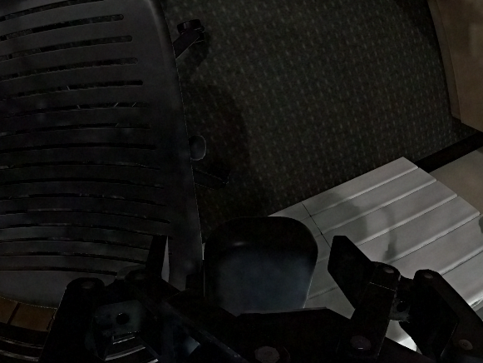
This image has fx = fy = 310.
Question: Please give the horizontal and the vertical move that line up the jaws with pixel (125,32). In inches, please. Tell me briefly.
Answer: Roughly 4.0 inches to the left and 6.1 inches up.

Question: Forward gap along the approach axis between gripper tips and pixel (125,32)? In inches, please. Tell me briefly.
Answer: Something like 7.5 inches.

